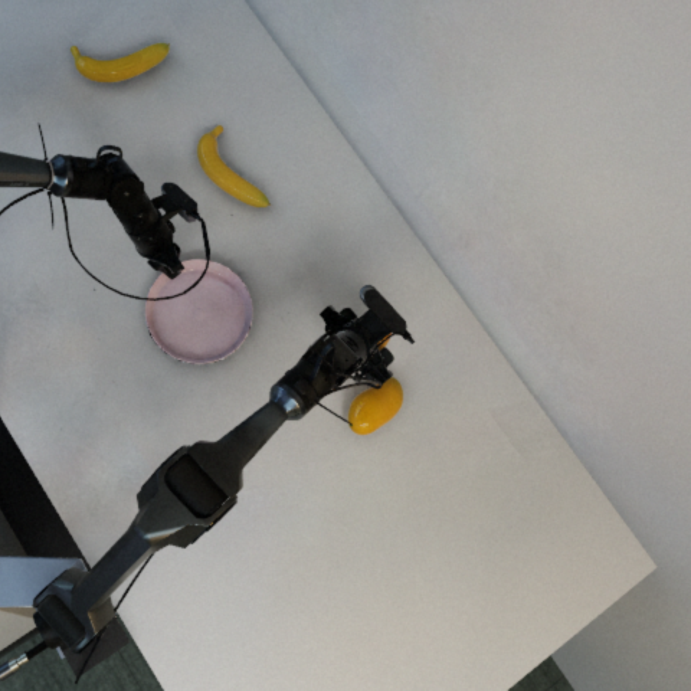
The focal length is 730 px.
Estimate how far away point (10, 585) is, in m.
1.163
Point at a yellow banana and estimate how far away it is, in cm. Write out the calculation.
Pixel: (113, 68)
Opposite edges: (74, 64), (160, 61)
Size in the image = √((160 - 74)² + (64 - 61)²) = 86 px
Physical size ≈ 15.7 cm
Distance = focal length · physical size / size in the image = 730 · 15.7 / 86 = 133.3 cm
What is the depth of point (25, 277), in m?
1.259
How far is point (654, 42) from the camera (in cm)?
73.8
